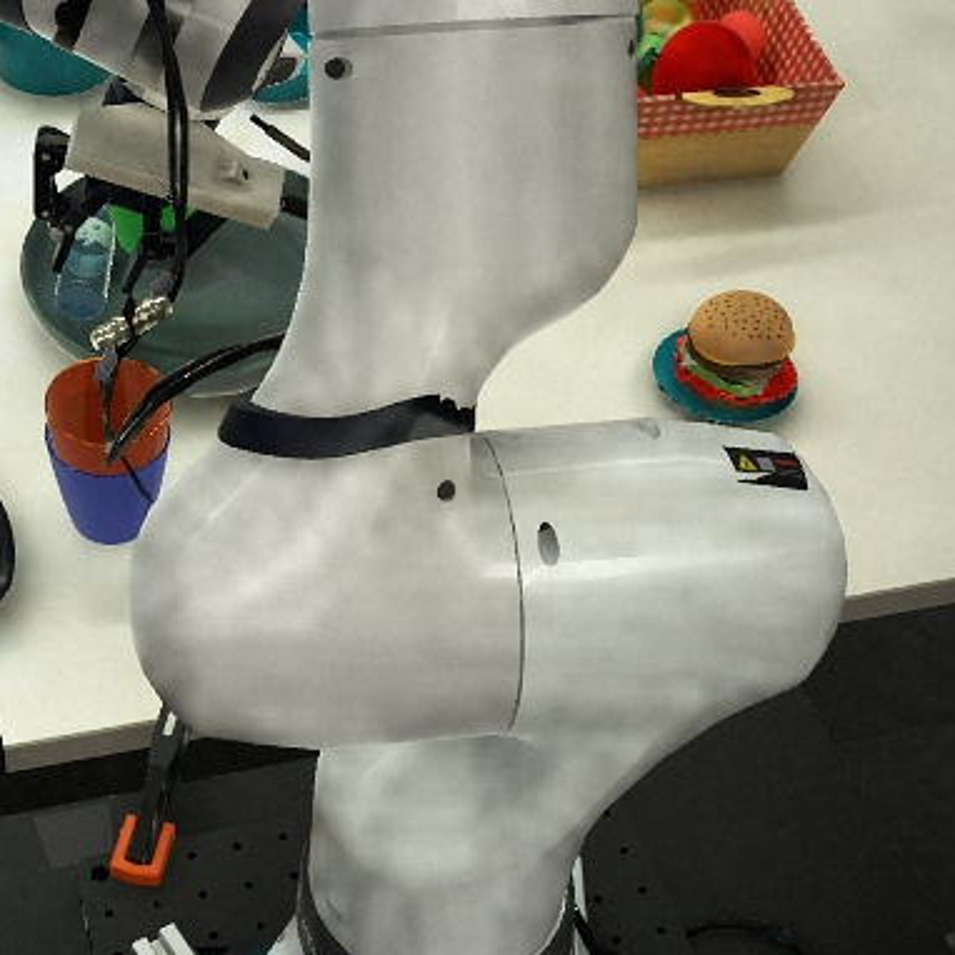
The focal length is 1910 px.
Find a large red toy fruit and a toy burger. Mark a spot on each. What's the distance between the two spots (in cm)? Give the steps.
Large red toy fruit: pixel (723, 61), depth ≈ 139.3 cm
Toy burger: pixel (721, 368), depth ≈ 127.3 cm
Offset in the image plane ≈ 23.5 cm
Depth offset = 139.3 - 127.3 = 12.0 cm
Total distance = √(offset in the image plane² + depth offset²) = √(23.5² + 12.0²) = 26.4 cm
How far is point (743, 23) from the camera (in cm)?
146.9
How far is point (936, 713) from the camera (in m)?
2.099
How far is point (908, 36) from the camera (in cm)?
161.7
